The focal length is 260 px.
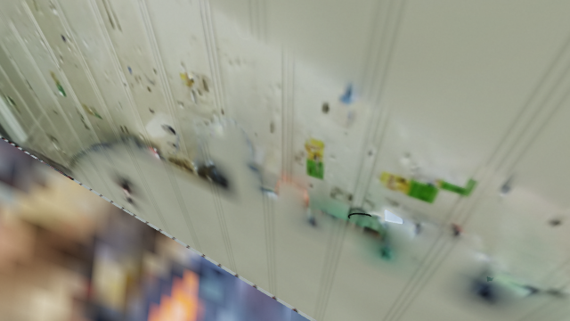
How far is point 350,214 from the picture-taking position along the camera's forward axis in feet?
2.03

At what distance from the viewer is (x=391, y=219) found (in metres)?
0.56
